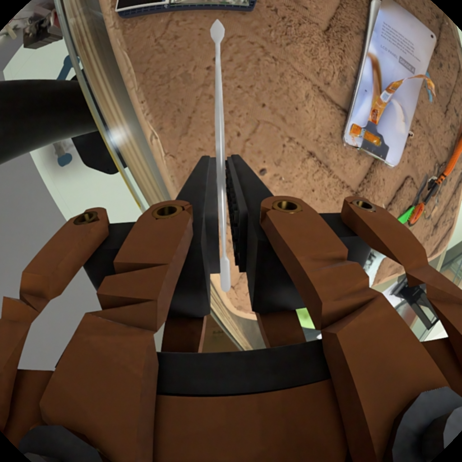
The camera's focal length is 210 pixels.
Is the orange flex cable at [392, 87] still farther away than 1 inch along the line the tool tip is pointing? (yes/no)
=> Yes.
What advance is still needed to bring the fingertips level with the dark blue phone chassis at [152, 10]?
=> 6.7 centimeters.
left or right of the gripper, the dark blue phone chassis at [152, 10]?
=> Left.
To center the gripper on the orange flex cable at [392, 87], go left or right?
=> Right.
